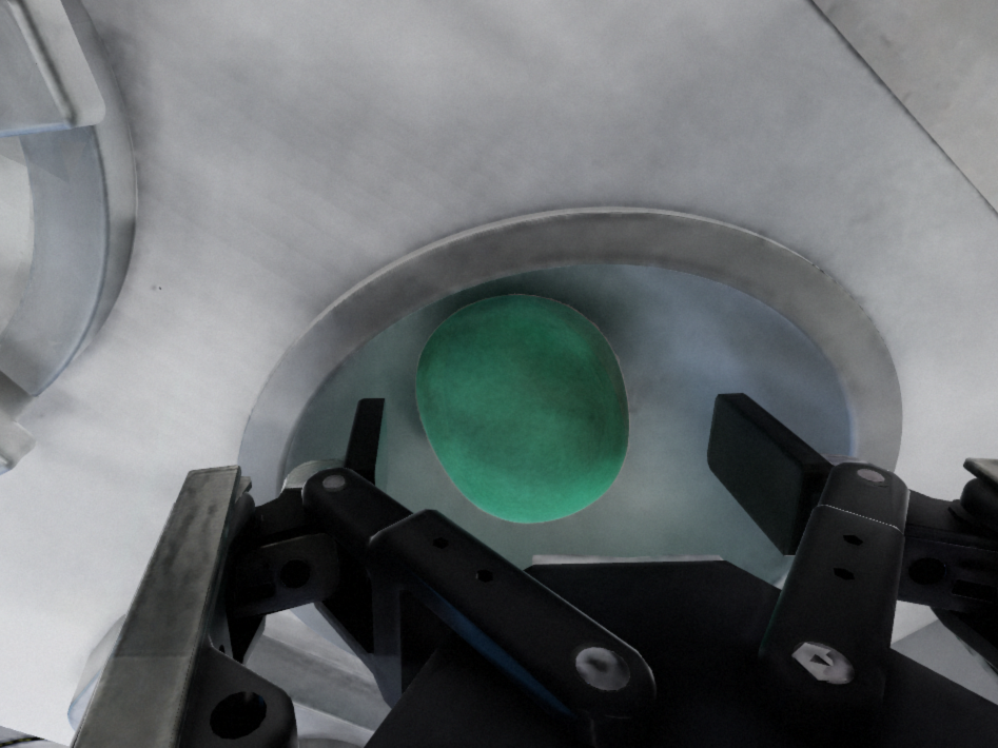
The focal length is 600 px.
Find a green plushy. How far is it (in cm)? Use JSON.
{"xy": [514, 397], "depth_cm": 15.0}
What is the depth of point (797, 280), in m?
0.12
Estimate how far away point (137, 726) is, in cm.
6.3
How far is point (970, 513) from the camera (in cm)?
10.4
